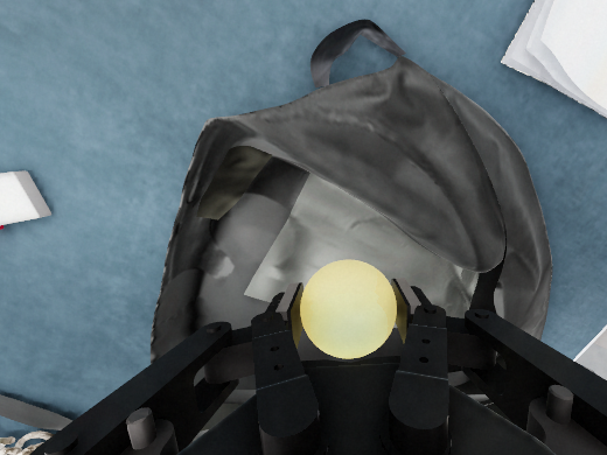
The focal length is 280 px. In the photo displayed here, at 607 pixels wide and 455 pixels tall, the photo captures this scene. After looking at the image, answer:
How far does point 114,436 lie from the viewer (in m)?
0.070

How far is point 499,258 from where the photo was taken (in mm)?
183

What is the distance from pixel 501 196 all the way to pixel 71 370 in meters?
0.429

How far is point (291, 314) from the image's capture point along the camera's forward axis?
0.394 feet

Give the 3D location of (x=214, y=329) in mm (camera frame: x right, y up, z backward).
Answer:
(-30, -38, -107)

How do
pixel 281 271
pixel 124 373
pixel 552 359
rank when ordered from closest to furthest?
pixel 552 359 < pixel 281 271 < pixel 124 373

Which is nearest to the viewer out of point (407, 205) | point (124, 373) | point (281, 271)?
point (407, 205)

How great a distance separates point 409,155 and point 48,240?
308 mm

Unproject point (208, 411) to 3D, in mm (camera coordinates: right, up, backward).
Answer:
(-30, -62, -97)

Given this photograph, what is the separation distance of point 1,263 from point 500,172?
1.379 ft

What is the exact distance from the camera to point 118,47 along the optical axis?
230mm

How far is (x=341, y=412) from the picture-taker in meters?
0.063

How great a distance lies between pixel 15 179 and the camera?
25.6 cm

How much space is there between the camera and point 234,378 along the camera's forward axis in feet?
0.354

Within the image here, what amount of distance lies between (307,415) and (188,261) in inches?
8.34

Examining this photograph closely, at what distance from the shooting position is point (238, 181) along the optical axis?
223 millimetres

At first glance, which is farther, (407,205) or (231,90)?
(231,90)

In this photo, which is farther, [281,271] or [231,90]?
[281,271]

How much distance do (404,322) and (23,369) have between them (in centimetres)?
39.4

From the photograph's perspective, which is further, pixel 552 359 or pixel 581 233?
pixel 581 233

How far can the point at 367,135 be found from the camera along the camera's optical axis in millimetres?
185

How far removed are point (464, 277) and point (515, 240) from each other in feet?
0.183

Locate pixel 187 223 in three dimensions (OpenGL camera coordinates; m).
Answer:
(-0.079, 0.002, -0.222)
